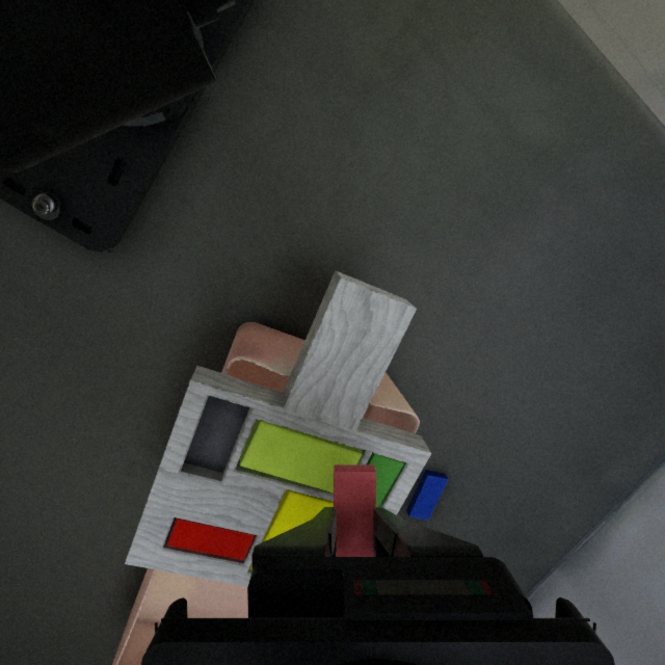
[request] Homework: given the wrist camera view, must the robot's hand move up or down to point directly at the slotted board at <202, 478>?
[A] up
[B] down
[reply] A
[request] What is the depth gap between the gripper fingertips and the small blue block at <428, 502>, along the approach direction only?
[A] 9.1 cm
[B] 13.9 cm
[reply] B
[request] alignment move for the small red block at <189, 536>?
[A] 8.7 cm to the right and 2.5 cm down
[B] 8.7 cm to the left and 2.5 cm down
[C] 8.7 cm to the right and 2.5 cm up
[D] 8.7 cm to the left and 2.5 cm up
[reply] B
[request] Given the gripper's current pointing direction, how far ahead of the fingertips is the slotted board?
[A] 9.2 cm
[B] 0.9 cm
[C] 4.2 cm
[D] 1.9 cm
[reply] D
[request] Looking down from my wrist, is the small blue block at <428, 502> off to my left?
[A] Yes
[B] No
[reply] B
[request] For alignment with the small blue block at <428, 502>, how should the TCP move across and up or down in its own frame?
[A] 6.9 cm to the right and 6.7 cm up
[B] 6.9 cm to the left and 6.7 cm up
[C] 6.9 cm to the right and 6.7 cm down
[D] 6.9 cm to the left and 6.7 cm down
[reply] C
